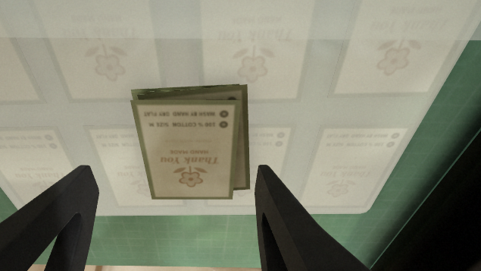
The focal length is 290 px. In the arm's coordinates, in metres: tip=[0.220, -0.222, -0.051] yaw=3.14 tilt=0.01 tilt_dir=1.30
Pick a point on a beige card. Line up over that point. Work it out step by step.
Beige card: at (200, 168)
Going straight down, the gripper lands at: (182, 119)
Gap right in the image ≈ 0.007 m
Gap up in the image ≈ -0.030 m
Image right, in the arm's axes = (cos(yaw), sin(yaw)) = (cos(3.14), sin(3.14)) = (-1.000, 0.002)
Image up, in the arm's axes = (-sin(yaw), cos(yaw)) = (-0.002, -1.000)
Move = gap right × image right + gap up × image up = 0.007 × (-1.000, 0.002) + (-0.030) × (-0.002, -1.000) = (-0.007, 0.030) m
Target = tip + move = (0.220, -0.222) + (-0.007, 0.030) = (0.213, -0.192) m
Distance to move = √((-0.007)² + 0.030²) = 0.031 m
Lined up before the move (within 0.02 m)? 0.031 ≥ 0.02, so no
